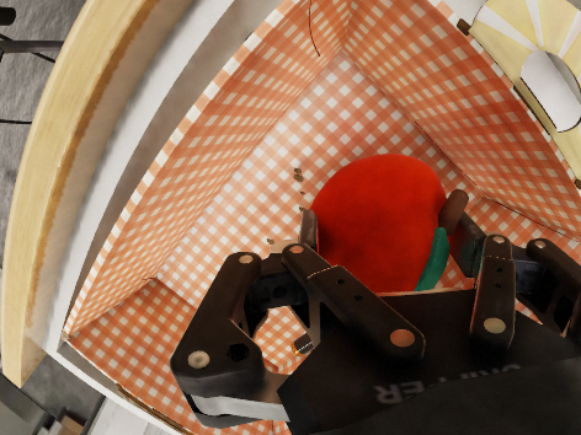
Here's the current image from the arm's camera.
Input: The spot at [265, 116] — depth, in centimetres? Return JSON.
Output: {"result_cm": 16.1}
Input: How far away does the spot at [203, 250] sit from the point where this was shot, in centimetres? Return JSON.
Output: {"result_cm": 23.0}
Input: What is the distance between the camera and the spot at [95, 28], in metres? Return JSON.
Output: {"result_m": 0.073}
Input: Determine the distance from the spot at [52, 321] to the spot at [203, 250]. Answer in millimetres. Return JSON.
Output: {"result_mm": 120}
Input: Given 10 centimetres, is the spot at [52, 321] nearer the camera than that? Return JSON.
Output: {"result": false}
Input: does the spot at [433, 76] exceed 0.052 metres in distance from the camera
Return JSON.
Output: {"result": true}
